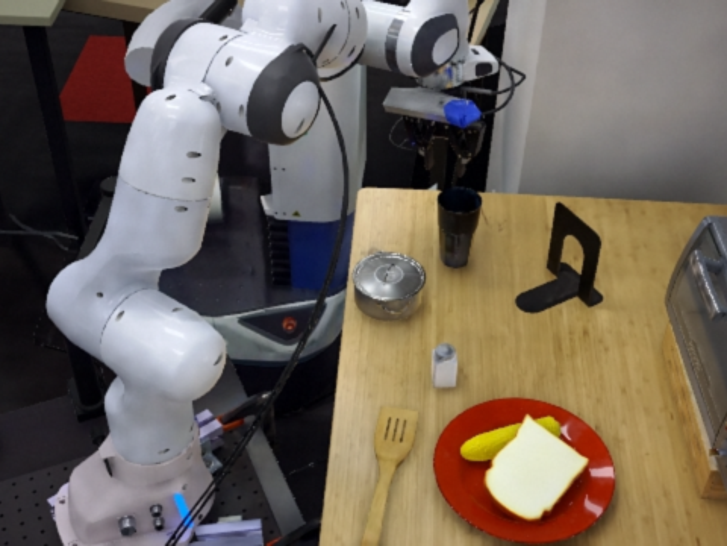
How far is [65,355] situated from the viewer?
279.3 centimetres

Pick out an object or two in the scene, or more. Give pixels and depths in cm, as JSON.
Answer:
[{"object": "silver lid", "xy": [388, 285], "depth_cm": 169.6}, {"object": "black bookend", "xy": [585, 288], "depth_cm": 173.3}, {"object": "wooden slotted spatula", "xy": [400, 451], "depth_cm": 150.3}, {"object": "black cup", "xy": [458, 240], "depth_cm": 176.8}, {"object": "white bread slice", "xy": [517, 473], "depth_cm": 142.9}]

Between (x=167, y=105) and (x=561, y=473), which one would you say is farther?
(x=561, y=473)

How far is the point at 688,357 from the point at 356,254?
61.1 centimetres

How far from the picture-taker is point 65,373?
8.998 ft

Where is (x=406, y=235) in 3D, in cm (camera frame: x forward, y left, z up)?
(188.9, -7.9, 6.8)

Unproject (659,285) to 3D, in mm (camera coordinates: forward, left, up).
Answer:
(1786, -516, -22)

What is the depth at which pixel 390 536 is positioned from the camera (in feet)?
4.602

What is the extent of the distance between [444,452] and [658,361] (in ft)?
1.345

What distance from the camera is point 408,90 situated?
1.612 meters

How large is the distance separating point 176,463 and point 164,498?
58 millimetres

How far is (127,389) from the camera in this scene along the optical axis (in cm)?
125.1

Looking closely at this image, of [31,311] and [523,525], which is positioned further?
[31,311]

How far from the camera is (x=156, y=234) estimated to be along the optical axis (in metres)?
1.173

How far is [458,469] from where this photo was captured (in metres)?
1.471

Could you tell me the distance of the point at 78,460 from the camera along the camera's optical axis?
1.597 m

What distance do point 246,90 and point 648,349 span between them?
84.9 centimetres

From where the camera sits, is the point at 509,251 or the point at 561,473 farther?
the point at 509,251
